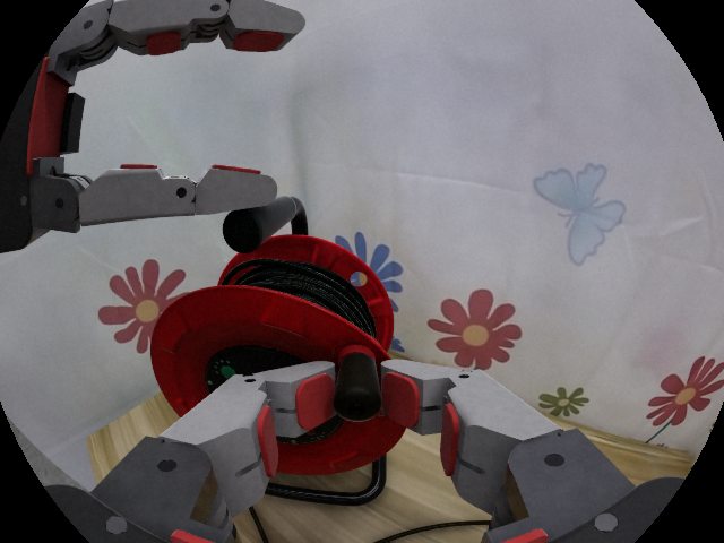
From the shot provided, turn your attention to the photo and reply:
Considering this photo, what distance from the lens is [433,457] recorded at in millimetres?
304

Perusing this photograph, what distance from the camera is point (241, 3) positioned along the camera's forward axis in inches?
3.34

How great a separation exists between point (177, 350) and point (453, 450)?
209mm

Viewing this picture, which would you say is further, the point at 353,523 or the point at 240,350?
the point at 353,523

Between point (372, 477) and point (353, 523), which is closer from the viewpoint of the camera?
point (353, 523)

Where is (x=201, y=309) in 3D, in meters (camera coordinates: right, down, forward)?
(-0.111, 0.026, 0.159)

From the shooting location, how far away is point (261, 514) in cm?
21.6

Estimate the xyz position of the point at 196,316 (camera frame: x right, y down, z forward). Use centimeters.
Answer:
(-11.8, 3.2, 16.1)

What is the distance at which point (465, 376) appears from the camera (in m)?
0.121

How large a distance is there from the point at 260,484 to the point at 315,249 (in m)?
0.243

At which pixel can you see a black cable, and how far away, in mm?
(419, 529), 197 mm

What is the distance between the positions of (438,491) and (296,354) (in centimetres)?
28.1

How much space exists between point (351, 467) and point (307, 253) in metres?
0.242

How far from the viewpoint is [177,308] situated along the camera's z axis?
0.517 ft

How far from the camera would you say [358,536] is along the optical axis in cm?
20.1

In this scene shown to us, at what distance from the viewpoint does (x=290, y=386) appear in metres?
0.124

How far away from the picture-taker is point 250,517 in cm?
20.8
